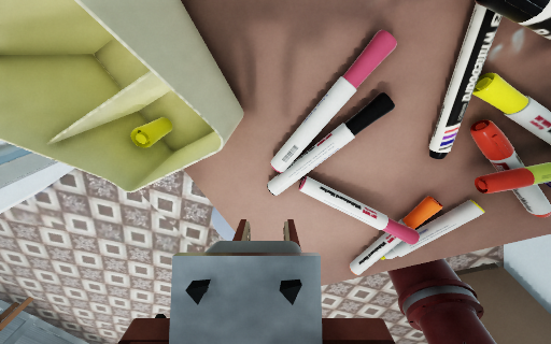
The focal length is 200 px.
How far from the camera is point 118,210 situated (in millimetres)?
1313

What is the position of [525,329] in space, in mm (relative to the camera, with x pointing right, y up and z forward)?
(1298, -818, 1059)

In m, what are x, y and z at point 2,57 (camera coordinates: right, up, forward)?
(-0.148, 0.062, 0.111)

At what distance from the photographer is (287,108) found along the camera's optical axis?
176 mm

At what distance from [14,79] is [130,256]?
1.860 meters

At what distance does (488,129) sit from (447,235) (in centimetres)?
13.9

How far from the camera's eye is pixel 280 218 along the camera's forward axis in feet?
0.791

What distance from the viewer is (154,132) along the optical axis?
162 millimetres

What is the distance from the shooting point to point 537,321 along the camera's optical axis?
106.0 centimetres

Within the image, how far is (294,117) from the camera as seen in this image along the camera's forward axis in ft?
0.592

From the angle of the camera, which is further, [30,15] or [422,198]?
[422,198]

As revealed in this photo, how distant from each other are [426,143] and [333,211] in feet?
0.362

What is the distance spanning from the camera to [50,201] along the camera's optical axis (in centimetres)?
131.2

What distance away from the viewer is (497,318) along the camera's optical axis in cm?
113.4

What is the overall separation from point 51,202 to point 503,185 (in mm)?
2004

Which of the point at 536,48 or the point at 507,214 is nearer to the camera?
the point at 536,48

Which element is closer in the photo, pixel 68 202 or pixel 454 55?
pixel 454 55
